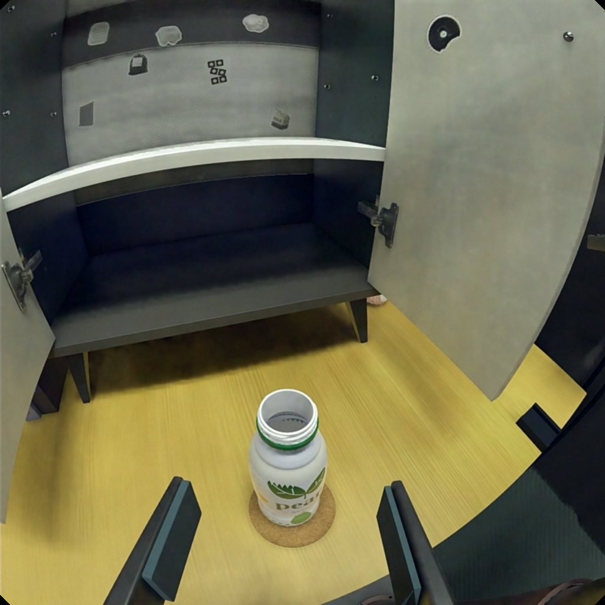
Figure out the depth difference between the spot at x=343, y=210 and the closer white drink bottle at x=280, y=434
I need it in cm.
36.3
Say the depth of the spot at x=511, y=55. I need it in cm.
13.3
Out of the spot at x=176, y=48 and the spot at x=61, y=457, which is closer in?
spot at x=61, y=457
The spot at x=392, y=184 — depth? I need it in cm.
33.6
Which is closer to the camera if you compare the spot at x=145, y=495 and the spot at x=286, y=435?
spot at x=286, y=435
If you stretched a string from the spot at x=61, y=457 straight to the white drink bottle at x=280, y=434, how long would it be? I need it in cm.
39.2
